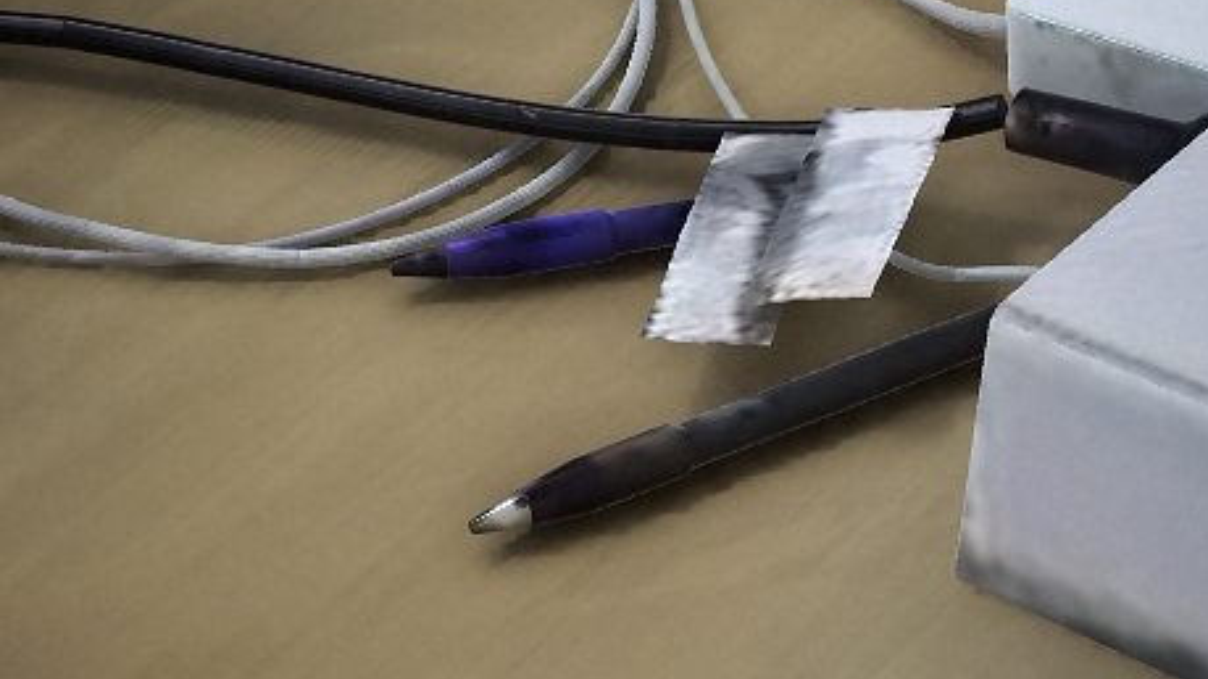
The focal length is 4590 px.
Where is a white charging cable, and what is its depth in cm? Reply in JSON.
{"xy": [353, 256], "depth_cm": 94.3}
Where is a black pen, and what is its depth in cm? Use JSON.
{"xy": [730, 435], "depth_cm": 88.4}
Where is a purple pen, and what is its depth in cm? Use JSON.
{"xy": [627, 230], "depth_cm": 93.9}
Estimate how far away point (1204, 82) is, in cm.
93.8
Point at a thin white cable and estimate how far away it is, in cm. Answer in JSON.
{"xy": [301, 243], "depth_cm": 94.9}
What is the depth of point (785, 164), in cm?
94.3
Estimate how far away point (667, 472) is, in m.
0.88
